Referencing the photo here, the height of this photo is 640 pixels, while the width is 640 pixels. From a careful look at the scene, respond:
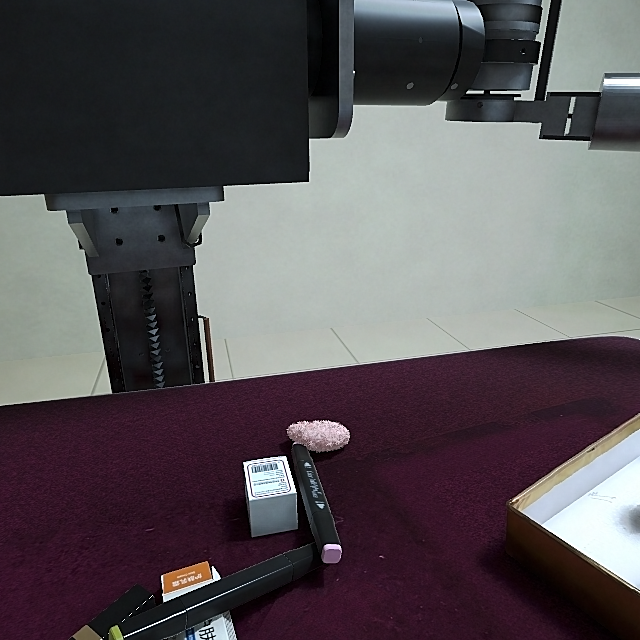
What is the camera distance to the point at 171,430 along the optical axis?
19.81 inches

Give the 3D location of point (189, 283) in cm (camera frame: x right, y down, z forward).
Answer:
(-19.4, -5.4, 74.0)

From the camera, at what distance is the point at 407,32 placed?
0.516 meters

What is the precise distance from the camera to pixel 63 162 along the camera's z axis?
422 millimetres

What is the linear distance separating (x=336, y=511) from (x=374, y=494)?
0.122 ft

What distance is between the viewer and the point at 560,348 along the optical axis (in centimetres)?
68.7

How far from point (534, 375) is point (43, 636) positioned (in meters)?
0.543

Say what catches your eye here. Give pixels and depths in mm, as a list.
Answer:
- pink plush charm (336,438): 453 mm

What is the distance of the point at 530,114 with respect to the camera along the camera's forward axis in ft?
1.983

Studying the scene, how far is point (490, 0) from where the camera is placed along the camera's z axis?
0.563m

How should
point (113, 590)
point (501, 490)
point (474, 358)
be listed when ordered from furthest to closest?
1. point (474, 358)
2. point (501, 490)
3. point (113, 590)

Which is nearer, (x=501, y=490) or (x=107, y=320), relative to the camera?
(x=501, y=490)

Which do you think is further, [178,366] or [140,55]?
[178,366]

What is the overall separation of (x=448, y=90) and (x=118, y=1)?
362 mm

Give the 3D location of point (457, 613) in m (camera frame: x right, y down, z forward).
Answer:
(0.085, 0.180, 0.307)

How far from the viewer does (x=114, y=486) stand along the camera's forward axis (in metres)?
0.422

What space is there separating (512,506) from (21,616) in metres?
0.319

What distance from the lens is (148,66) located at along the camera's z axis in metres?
0.423
